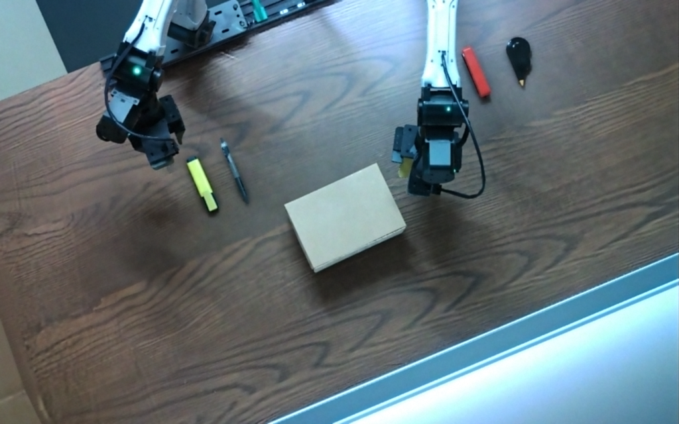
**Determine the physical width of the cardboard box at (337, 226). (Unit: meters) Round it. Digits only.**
0.2

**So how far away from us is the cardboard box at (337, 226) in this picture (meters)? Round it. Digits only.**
2.3

